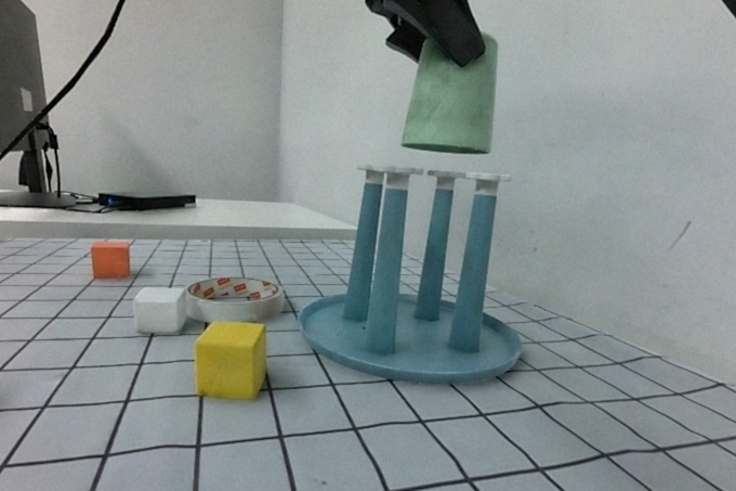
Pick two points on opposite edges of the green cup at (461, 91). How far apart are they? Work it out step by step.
Physical span ≈ 6.4 cm
Opposite edges: (412, 87), (495, 94)
Span in the image = √((495 − 412)² + (94 − 87)²) = 83 px
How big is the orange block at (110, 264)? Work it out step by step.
Physical span ≈ 4.1 cm
Opposite edges: (110, 241), (110, 278)
Span in the image = 278 − 241 = 37 px
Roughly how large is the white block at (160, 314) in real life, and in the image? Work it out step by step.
Physical span ≈ 3.6 cm
Opposite edges: (160, 288), (160, 332)
Span in the image = 332 − 288 = 44 px
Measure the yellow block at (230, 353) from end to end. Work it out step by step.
Physical span ≈ 4.7 cm
Opposite edges: (230, 321), (230, 398)
Span in the image = 398 − 321 = 77 px
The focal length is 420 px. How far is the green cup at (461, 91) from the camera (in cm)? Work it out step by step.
Depth = focal length × physical span ÷ span in the image = 420 × 6.4 ÷ 83 = 32.4 cm
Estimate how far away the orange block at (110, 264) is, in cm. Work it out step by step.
Depth = focal length × physical span ÷ span in the image = 420 × 4.1 ÷ 37 = 46.5 cm
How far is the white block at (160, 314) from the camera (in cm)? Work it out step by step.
Depth = focal length × physical span ÷ span in the image = 420 × 3.6 ÷ 44 = 34.4 cm
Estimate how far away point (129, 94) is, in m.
1.384
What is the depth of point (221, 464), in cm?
18.8
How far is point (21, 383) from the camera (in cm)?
24.0
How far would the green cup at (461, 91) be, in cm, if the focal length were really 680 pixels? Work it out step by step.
Depth = focal length × physical span ÷ span in the image = 680 × 6.4 ÷ 83 = 52.4 cm
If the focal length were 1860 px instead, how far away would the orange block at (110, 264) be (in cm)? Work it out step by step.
Depth = focal length × physical span ÷ span in the image = 1860 × 4.1 ÷ 37 = 206.1 cm
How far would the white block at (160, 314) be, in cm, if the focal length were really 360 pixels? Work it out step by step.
Depth = focal length × physical span ÷ span in the image = 360 × 3.6 ÷ 44 = 29.5 cm
